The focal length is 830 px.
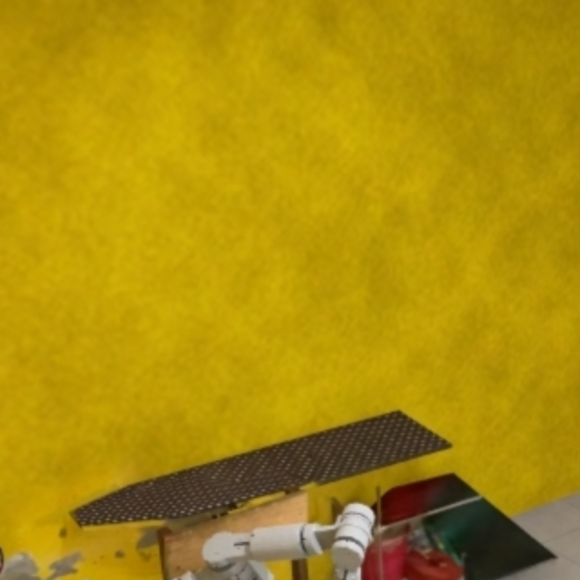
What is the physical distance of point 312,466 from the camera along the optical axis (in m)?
3.083

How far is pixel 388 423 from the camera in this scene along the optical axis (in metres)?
3.471

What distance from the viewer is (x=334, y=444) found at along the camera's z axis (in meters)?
3.274

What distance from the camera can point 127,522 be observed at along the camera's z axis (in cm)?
271.0

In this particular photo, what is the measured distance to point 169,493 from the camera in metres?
2.910

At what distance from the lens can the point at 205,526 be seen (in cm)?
203.0
